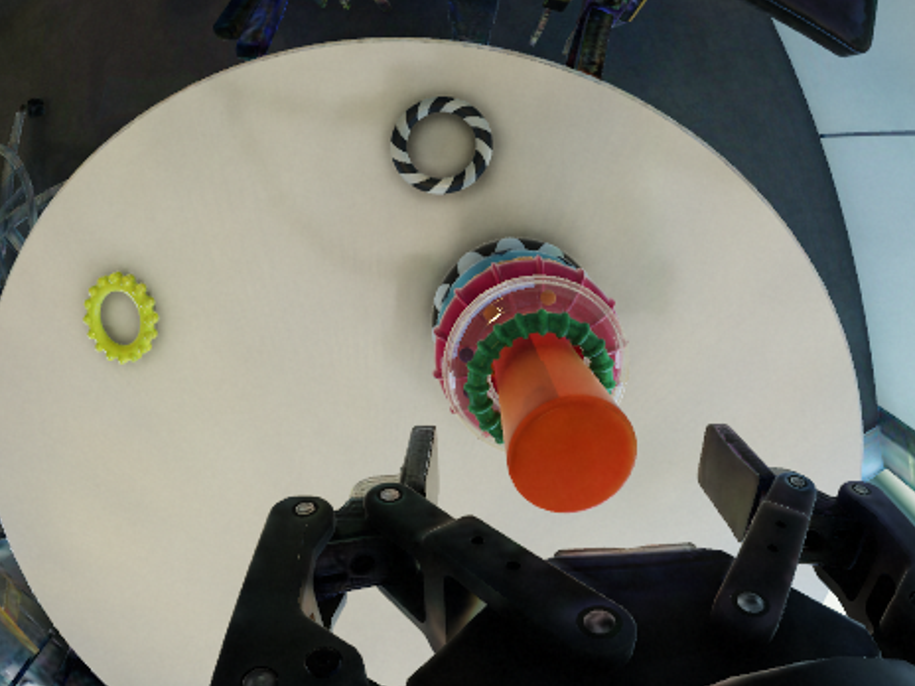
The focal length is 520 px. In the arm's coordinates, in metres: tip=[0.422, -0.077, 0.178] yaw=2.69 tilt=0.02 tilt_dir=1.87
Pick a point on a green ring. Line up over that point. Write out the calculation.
Green ring: at (582, 332)
Spot straight below the gripper: (523, 321)
Offset right in the picture ≈ 0.012 m
Offset up in the picture ≈ 0.024 m (measured in the arm's xy plane; from this camera angle, the point appears below the landing spot)
Picture right, in the arm's axes = (cos(yaw), sin(yaw)) = (cos(2.69), sin(2.69)) = (-0.900, 0.436)
Picture up, in the arm's axes = (-sin(yaw), cos(yaw)) = (-0.436, -0.900)
Move = offset right × picture right + offset up × picture up = 0.012 × (-0.900, 0.436) + 0.024 × (-0.436, -0.900) = (-0.021, -0.016) m
New position = tip + move = (0.422, -0.077) + (-0.021, -0.016) = (0.401, -0.093) m
Length of the move = √((-0.021)² + (-0.016)²) = 0.026 m
Already lined up (within 0.02 m)? 0.026 ≥ 0.02, so no
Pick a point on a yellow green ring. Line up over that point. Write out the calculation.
Yellow green ring: at (148, 318)
Spot straight below the gripper: (523, 321)
Offset right in the picture ≈ -0.256 m
Offset up in the picture ≈ 0.010 m
Picture right, in the arm's axes = (cos(yaw), sin(yaw)) = (cos(2.69), sin(2.69)) = (-0.900, 0.436)
Picture up, in the arm's axes = (-sin(yaw), cos(yaw)) = (-0.436, -0.900)
Move = offset right × picture right + offset up × picture up = -0.256 × (-0.900, 0.436) + 0.010 × (-0.436, -0.900) = (0.226, -0.121) m
New position = tip + move = (0.422, -0.077) + (0.226, -0.121) = (0.648, -0.198) m
Length of the move = √(0.226² + (-0.121)²) = 0.256 m
Already lined up (within 0.02 m)? 0.256 ≥ 0.02, so no
